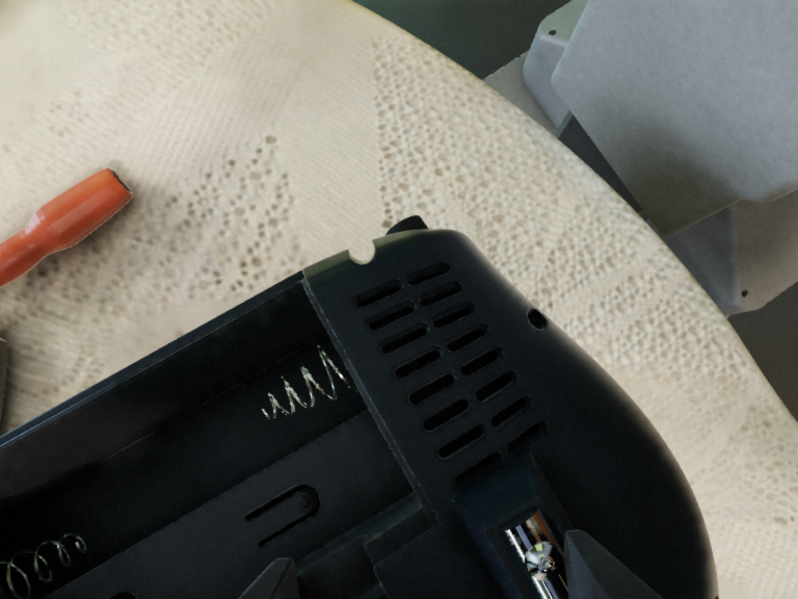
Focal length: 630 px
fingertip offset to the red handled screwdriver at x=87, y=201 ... 15.8 centimetres left, 1.4 centimetres up, 22.0 centimetres forward
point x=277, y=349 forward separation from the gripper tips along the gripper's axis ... 8.5 centimetres
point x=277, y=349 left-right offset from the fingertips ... 4.2 centimetres left
